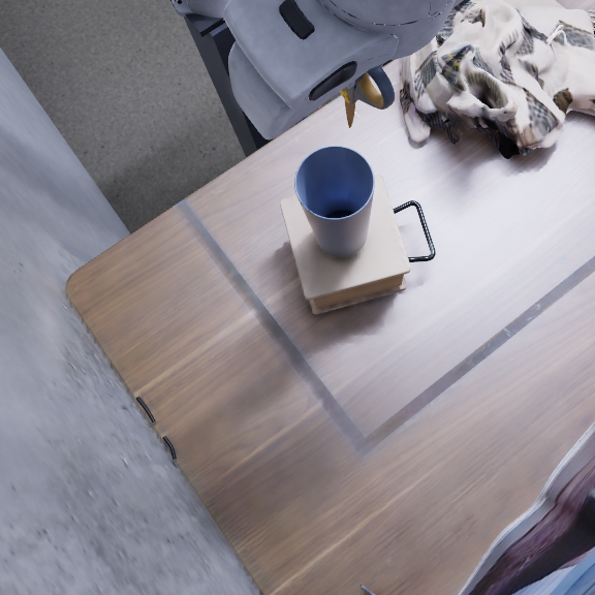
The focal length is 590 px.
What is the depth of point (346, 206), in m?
0.810
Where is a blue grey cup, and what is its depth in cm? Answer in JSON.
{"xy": [321, 178], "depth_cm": 72.2}
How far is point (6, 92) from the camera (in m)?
1.581
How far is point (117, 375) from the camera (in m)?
0.895
